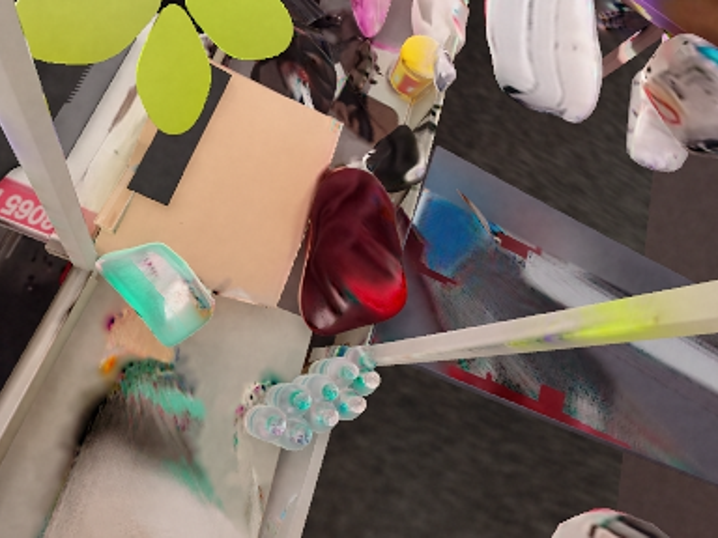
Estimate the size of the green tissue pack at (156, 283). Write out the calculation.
Actual size ≈ 18.9 cm
Endpoints: (126, 248), (197, 330)
Apparent size = sqrt((197 - 126)^2 + (330 - 248)^2) = 108 px
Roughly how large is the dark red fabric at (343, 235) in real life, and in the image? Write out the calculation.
Actual size ≈ 37.2 cm
Endpoints: (334, 168), (357, 328)
Apparent size = sqrt((357 - 334)^2 + (328 - 168)^2) = 162 px
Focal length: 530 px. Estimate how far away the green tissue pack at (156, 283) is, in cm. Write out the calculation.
Distance from the camera = focal length * actual size / apparent size = 530 * 18.9 / 108 = 92.8 cm
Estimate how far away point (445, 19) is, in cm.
144.7
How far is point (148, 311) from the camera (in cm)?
89.9
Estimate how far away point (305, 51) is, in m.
1.194
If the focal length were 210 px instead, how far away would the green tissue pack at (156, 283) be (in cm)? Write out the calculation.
Distance from the camera = focal length * actual size / apparent size = 210 * 18.9 / 108 = 36.7 cm
